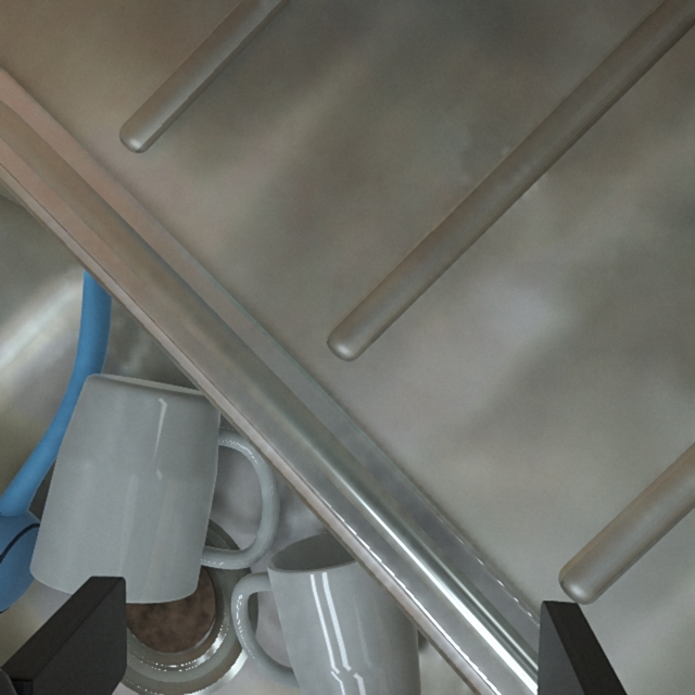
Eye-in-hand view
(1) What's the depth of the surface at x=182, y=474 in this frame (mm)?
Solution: 345 mm.
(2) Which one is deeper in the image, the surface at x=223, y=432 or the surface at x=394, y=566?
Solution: The surface at x=223, y=432.
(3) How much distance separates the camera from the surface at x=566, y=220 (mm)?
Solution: 216 mm.
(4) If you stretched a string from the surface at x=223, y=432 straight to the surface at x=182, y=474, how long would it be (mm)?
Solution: 35 mm.
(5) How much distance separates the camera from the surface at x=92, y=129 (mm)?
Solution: 247 mm.
